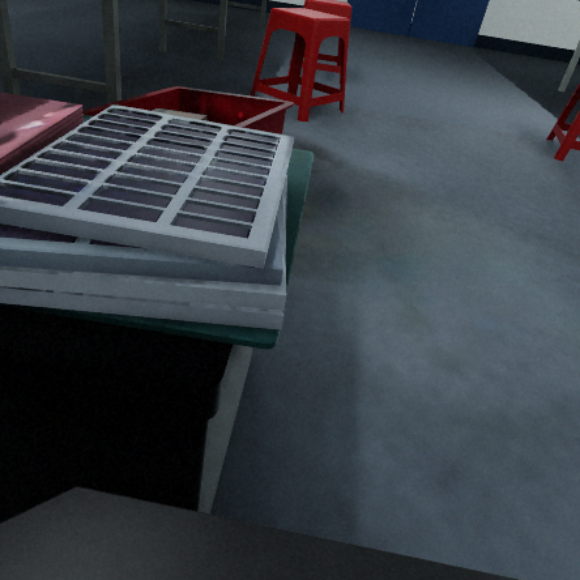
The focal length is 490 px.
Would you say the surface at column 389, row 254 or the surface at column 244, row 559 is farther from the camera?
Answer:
the surface at column 389, row 254
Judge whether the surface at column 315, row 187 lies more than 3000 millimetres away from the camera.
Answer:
nope
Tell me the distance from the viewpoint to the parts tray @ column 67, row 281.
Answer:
418 millimetres
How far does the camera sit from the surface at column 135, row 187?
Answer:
481 millimetres
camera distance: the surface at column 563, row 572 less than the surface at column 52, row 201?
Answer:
nope
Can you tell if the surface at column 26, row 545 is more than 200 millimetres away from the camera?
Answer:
yep
